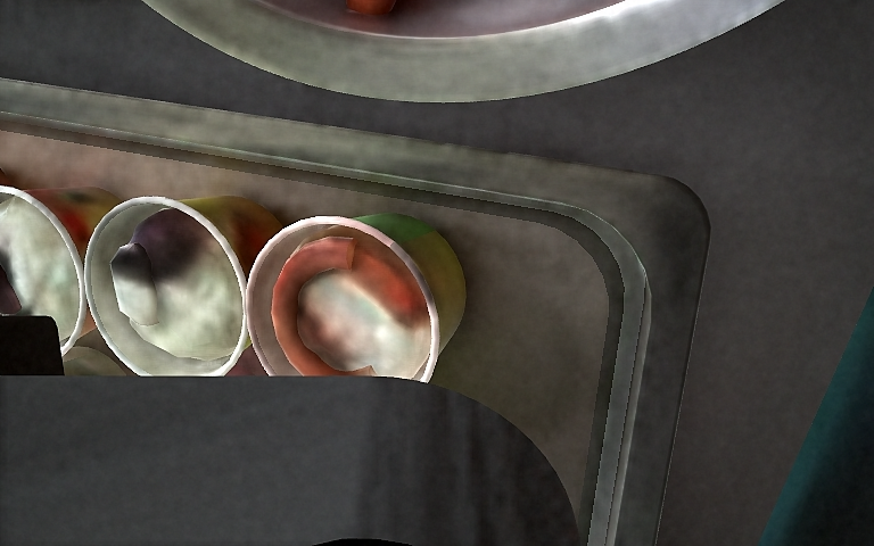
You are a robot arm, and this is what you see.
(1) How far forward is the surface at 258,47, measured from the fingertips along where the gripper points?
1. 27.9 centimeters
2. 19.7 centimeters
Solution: 2.
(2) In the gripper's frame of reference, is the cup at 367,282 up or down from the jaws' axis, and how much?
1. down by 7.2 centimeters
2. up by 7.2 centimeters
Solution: 1.
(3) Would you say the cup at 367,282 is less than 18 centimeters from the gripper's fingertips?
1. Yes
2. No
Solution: 2.
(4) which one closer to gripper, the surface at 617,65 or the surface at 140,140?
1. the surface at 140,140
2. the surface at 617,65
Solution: 2.
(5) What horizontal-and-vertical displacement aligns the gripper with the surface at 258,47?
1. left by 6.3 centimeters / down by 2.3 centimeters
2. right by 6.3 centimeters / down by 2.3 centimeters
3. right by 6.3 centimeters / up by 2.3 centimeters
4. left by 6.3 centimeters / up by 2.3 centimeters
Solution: 4.
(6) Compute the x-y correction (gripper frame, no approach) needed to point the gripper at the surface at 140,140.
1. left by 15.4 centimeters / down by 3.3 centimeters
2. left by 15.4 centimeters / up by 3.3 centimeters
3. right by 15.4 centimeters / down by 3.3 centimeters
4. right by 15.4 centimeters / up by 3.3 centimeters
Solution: 1.
